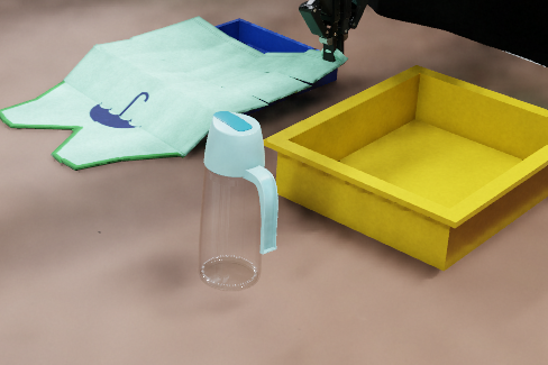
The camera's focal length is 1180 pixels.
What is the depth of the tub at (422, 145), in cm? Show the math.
Real span ≈ 32.5 cm
Edges: (297, 122), (536, 204)
Span in pixels = √((536 − 297)² + (204 − 122)²) = 253 px
Distance from the camera = focal length × real span / span in pixels = 1180 × 32.5 / 253 = 151.6 cm
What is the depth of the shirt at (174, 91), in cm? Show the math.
Real span ≈ 46.1 cm
Edges: (37, 129), (323, 50)
Span in pixels = √((323 − 37)² + (129 − 50)²) = 297 px
Distance from the camera = focal length × real span / span in pixels = 1180 × 46.1 / 297 = 183.2 cm
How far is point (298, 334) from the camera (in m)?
1.273
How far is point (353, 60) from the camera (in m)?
1.967
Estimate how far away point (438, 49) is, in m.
2.017
